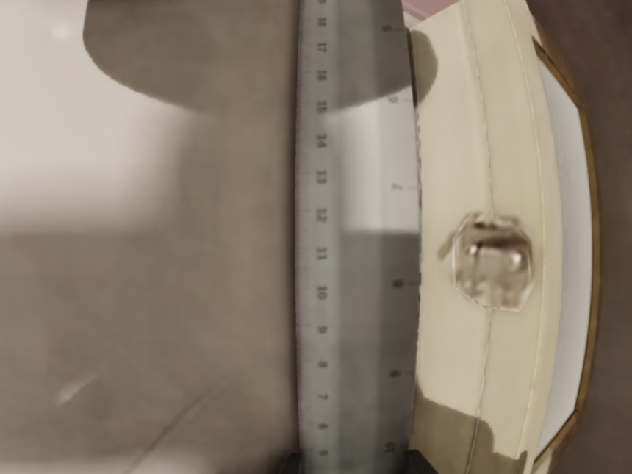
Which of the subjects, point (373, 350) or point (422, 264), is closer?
point (373, 350)

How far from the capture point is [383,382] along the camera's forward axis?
0.084 metres

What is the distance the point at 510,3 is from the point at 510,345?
11.5 cm

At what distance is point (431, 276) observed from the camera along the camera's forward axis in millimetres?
110

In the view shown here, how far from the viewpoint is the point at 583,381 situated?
0.124m

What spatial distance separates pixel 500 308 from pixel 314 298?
55 millimetres

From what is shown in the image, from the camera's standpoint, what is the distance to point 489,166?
92 mm

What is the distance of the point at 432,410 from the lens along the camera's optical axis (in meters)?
0.104

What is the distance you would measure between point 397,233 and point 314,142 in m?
0.033

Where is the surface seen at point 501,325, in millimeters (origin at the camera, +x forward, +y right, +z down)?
(85, 55, 26)

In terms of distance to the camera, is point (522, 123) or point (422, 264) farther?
point (422, 264)

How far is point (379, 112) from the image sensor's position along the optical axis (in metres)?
0.085

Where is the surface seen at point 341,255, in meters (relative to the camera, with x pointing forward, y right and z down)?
(0.085, 0.007, 0.005)

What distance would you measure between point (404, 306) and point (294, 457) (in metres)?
0.053

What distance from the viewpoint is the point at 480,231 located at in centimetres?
9.0

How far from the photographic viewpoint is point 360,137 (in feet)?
0.279

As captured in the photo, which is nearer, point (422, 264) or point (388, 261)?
point (388, 261)
